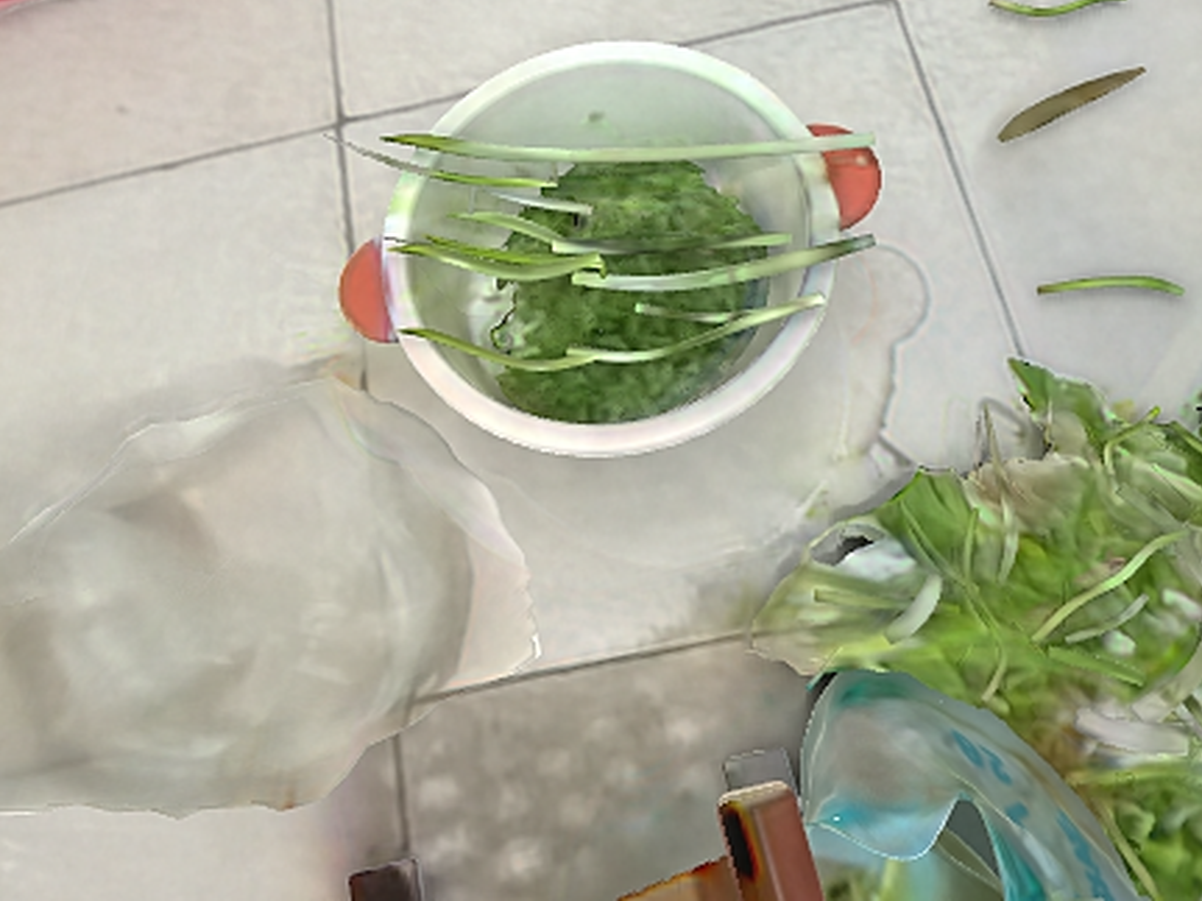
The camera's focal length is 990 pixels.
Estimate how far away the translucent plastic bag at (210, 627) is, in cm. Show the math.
Actual size ≈ 23.3 cm
Edge pixels: (105, 465), (321, 797)
Size in pixels = √((321 − 105)² + (797 − 465)²) = 396 px
Distance from the camera = focal length × actual size ÷ size in pixels = 990 × 23.3 ÷ 396 = 58.2 cm
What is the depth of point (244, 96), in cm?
75.0
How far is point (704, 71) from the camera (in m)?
0.578
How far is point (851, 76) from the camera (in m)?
0.679
